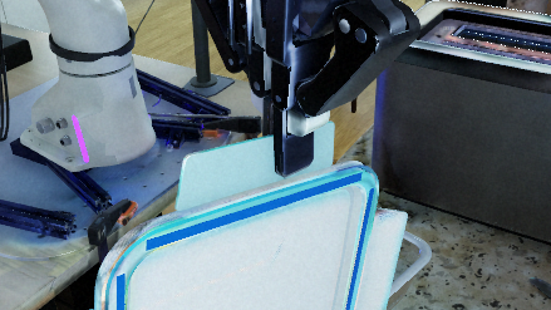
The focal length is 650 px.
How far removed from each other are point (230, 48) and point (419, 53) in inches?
16.38

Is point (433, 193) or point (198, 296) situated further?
point (433, 193)

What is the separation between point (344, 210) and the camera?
1.237 feet

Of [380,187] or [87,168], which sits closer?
[380,187]

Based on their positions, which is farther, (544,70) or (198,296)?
(544,70)

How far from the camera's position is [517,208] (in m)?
0.694

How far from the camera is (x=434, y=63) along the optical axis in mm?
677

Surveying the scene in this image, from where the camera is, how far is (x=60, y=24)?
0.891 m

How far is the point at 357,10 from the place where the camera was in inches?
9.54

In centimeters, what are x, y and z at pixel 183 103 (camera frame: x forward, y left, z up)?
(119.6, 16.7, 9.3)

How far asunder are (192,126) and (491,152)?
21.75 inches

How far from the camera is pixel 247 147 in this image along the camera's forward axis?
30.4 cm

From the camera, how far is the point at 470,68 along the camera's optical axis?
2.158ft

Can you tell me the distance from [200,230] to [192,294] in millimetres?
42

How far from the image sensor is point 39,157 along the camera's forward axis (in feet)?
3.406

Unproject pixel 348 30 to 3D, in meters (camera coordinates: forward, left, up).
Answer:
(0.245, -0.027, 0.046)

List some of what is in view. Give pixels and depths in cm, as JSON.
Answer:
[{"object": "silver toaster", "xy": [515, 131], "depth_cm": 65.6}]

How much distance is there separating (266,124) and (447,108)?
418 millimetres
